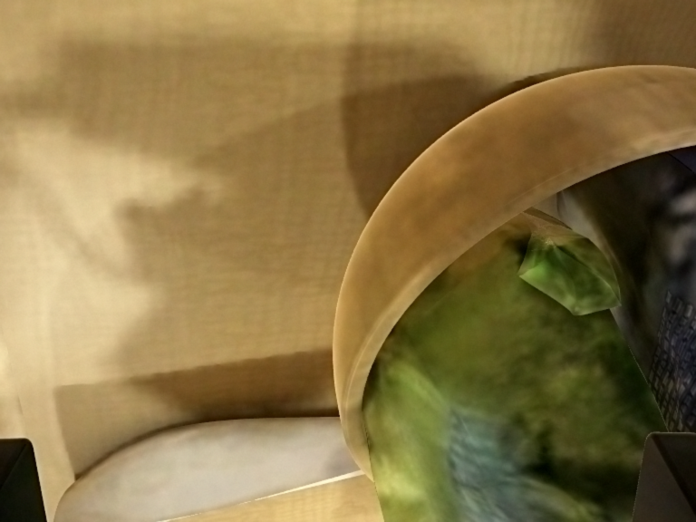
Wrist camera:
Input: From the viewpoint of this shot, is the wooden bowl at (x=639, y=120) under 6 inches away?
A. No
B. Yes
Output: A
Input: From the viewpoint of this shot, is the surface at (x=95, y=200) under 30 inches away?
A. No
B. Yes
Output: B
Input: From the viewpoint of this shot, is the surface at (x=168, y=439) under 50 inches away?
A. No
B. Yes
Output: B
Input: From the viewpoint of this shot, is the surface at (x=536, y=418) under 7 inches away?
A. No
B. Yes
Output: A
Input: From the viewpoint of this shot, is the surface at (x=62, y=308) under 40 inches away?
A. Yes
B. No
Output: A
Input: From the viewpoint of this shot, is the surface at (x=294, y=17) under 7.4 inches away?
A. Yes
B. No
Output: B
